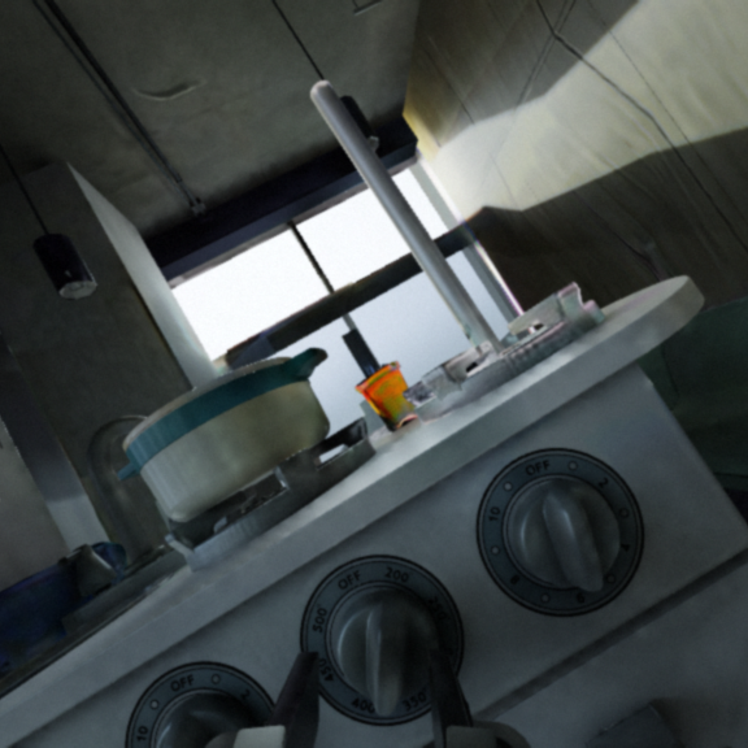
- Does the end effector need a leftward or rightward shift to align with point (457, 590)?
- Right!
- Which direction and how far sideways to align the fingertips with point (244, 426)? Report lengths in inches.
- 3.1 in to the left, more or less.
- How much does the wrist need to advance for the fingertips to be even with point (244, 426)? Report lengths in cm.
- 9.4 cm.
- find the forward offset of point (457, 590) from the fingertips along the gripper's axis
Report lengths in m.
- 0.020 m.
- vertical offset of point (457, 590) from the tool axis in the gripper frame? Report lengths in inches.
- The gripper should go 0.8 in up.
